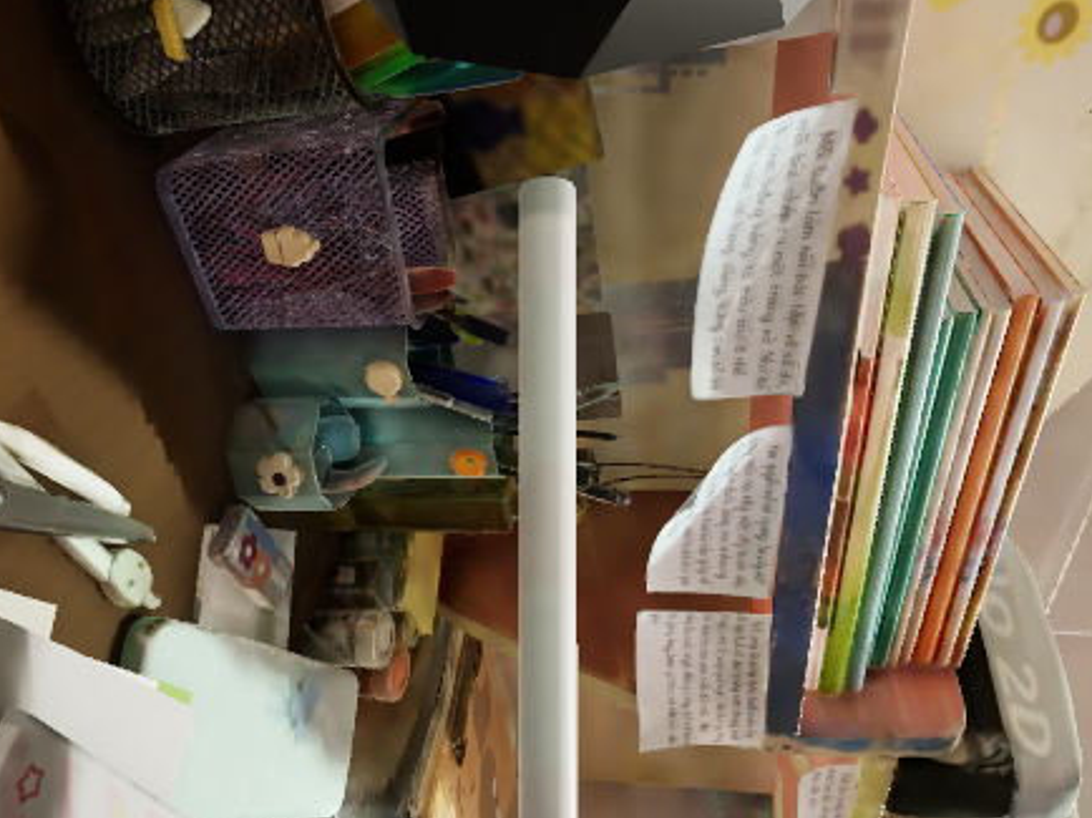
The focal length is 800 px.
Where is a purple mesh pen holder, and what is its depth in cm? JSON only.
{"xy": [174, 184], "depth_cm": 32.5}
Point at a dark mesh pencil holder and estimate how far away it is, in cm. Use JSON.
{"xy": [174, 28], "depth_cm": 26.7}
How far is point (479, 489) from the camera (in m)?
0.45
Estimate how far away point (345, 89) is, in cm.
28.2
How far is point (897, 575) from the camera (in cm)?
40.0
